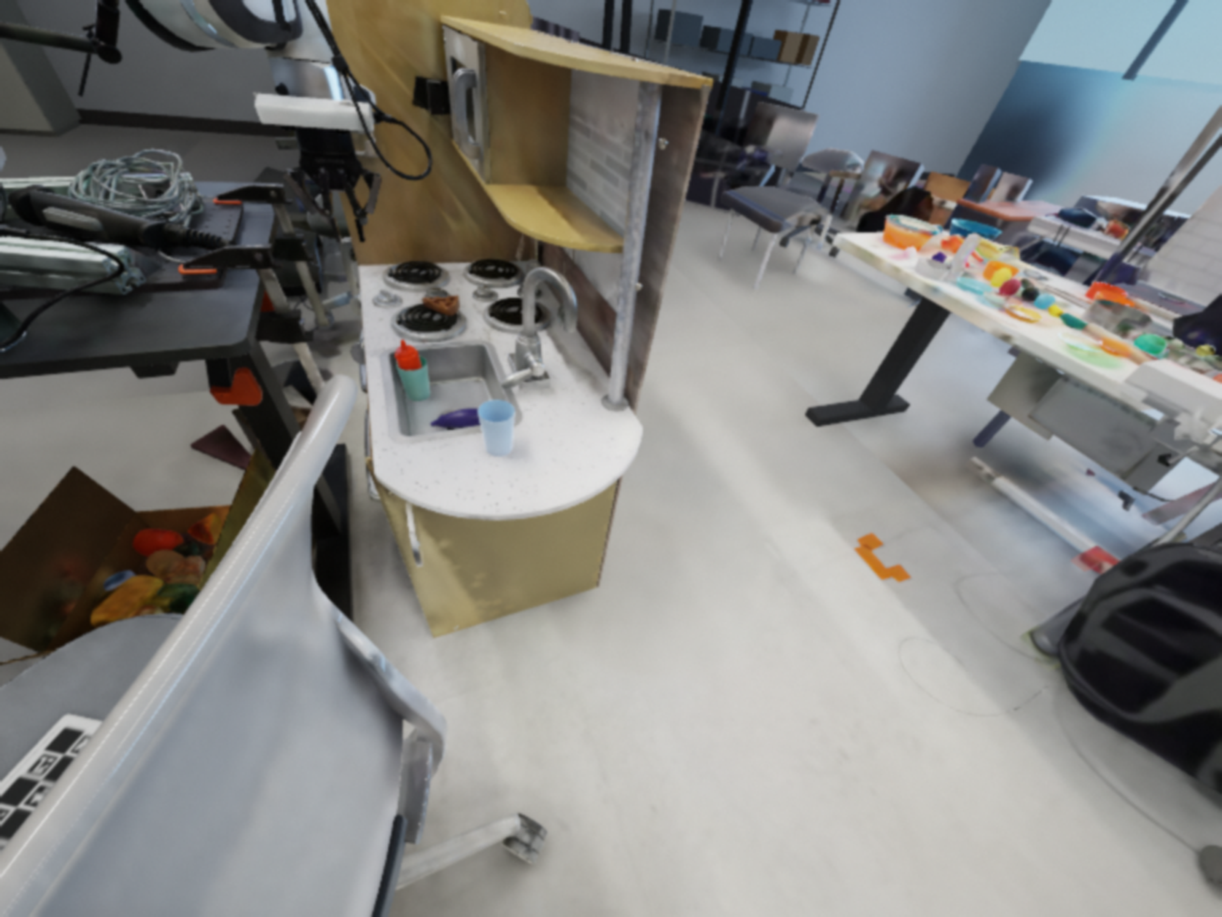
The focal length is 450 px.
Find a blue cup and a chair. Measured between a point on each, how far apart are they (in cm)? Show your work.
Blue cup: pixel (495, 416), depth: about 62.3 cm
Chair: pixel (296, 701), depth: about 32.5 cm
Offset across the image: about 24.3 cm
Depth offset = 62.3 - 32.5 = 29.8 cm
Straight-line distance = sqrt(offset across the image^2 + depth offset^2) = sqrt(24.3^2 + 29.8^2) = 38.5 cm
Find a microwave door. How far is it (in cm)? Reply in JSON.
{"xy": [459, 48], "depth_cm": 69.4}
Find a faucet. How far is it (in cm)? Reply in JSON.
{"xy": [564, 284], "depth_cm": 61.8}
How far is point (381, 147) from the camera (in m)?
0.864
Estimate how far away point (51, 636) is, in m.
0.759
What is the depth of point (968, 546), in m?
1.381
